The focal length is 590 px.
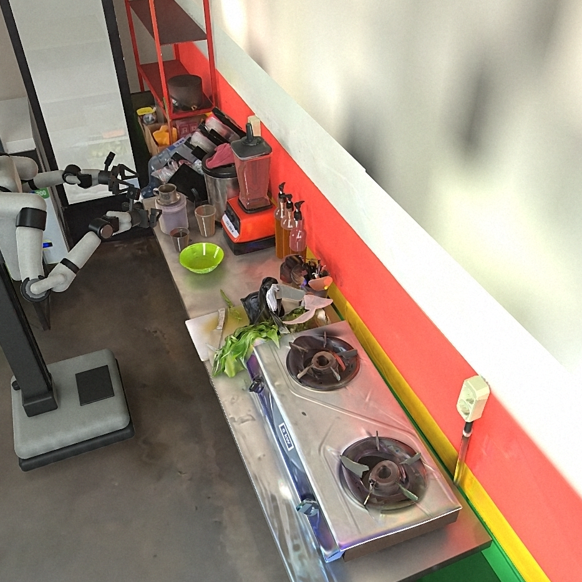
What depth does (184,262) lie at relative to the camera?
2371 millimetres

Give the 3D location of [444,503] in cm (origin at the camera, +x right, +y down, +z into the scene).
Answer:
(38.2, 52.7, 148.5)

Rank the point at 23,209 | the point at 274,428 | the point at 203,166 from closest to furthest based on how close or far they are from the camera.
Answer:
the point at 274,428 → the point at 23,209 → the point at 203,166

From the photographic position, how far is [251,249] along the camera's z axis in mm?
2455

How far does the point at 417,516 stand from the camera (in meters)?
1.46

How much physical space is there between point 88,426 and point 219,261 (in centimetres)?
91.9

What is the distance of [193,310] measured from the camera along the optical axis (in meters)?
2.20

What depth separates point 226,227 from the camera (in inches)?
97.36

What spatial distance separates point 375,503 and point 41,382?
5.354 ft

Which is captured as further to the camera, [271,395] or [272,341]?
[272,341]

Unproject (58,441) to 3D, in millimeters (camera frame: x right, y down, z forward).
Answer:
(-978, 634, 2496)

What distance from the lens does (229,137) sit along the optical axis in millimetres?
2630

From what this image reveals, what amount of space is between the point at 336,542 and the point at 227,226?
4.647ft

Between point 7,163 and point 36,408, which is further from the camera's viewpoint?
point 36,408

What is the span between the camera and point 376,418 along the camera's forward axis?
168.5 centimetres

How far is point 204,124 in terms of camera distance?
102.17 inches

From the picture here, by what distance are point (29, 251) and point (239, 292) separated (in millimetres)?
761
